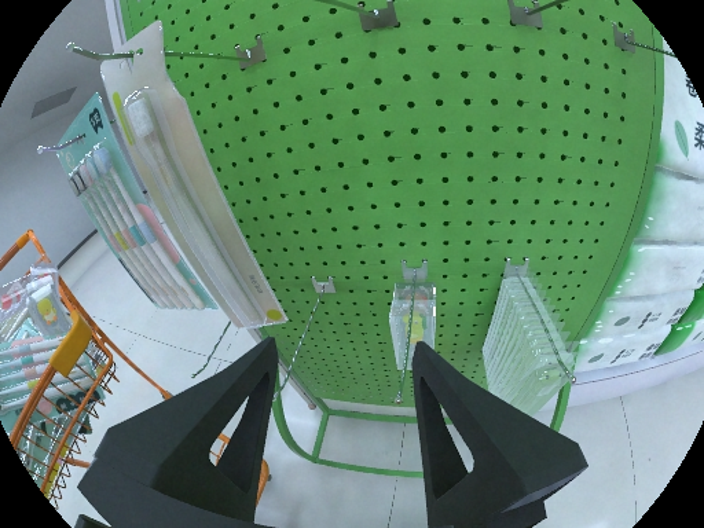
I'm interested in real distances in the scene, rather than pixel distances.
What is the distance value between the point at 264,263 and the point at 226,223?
0.208 m

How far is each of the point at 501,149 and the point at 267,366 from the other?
248 mm

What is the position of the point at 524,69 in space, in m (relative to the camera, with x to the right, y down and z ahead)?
(0.146, -0.165, 0.148)

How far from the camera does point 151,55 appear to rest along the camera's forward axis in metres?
0.085

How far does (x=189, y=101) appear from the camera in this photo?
223mm

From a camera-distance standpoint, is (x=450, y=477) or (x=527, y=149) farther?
(x=527, y=149)

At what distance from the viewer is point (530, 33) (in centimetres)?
12.4

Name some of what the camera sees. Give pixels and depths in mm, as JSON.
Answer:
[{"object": "teal blister pack", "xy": [173, 283], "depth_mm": 221}, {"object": "steel hook", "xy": [381, 15], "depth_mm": 148}, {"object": "pale toothbrush card pack", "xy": [182, 157], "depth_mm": 129}]

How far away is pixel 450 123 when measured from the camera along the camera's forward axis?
200mm

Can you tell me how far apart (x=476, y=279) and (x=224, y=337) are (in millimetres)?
1183

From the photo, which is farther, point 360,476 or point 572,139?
point 360,476

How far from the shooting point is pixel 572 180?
0.640ft

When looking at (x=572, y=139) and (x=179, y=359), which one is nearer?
(x=572, y=139)

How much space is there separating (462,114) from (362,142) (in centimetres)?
9.6

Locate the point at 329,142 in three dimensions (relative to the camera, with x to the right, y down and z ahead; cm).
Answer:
(-2.2, -11.7, 23.6)

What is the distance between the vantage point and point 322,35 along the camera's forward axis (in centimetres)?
16.8

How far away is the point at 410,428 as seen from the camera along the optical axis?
694mm

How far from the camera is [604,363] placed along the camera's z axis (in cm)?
43.5
